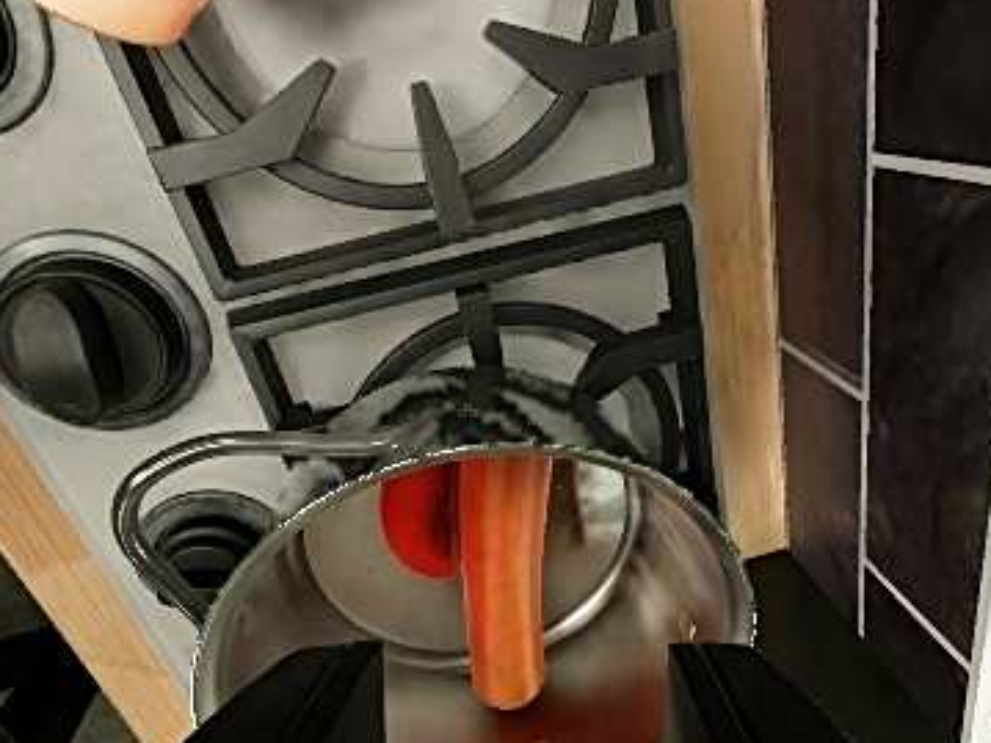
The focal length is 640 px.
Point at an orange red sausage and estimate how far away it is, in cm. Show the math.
Position in the image: (517, 490)
Edge pixels: (464, 582), (541, 582)
Apparent span = 541 − 464 = 77 px
Real span ≈ 2.2 cm
Distance from the camera = focal length × real span / apparent span = 640 × 2.2 / 77 = 18.3 cm
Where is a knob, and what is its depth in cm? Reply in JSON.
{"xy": [62, 313], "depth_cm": 15.6}
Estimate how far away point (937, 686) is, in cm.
19.5
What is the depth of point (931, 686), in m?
0.198
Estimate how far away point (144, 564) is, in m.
0.128
